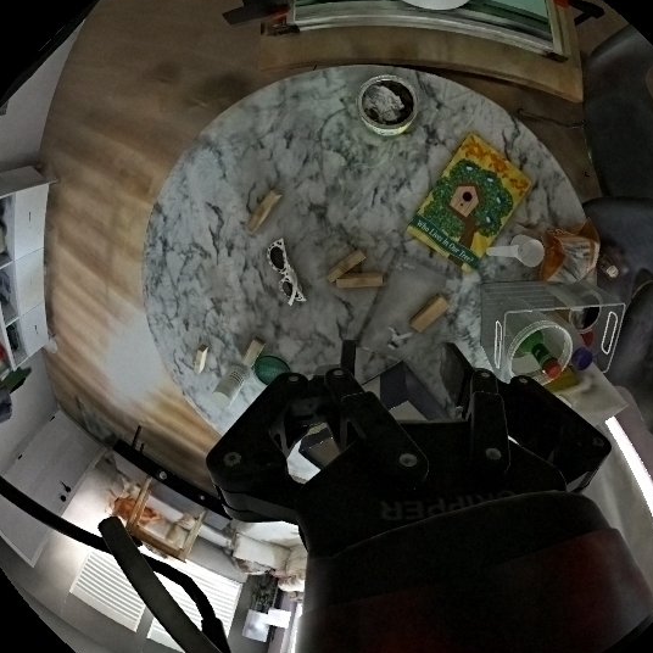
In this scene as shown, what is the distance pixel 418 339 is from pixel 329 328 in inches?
6.69

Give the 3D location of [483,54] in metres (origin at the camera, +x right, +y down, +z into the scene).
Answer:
(0.246, -0.460, 0.275)

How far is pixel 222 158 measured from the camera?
1.391 feet

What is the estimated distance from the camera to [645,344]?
0.667 metres

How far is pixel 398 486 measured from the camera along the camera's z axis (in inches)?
2.52

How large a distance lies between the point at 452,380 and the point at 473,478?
0.077m

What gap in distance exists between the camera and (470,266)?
0.432 meters

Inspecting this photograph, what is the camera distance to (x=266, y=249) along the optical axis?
0.493 meters

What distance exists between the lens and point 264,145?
404 mm

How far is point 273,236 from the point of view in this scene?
48.0cm

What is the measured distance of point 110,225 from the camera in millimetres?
1344

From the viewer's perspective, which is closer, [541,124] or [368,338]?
[368,338]

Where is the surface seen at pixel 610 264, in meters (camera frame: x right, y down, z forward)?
(0.864, -0.200, 0.561)

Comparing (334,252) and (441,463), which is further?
(334,252)

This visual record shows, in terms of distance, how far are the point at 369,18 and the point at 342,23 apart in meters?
0.047

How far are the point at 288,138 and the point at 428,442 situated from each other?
47.0cm

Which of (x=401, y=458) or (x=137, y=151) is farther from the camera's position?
(x=137, y=151)
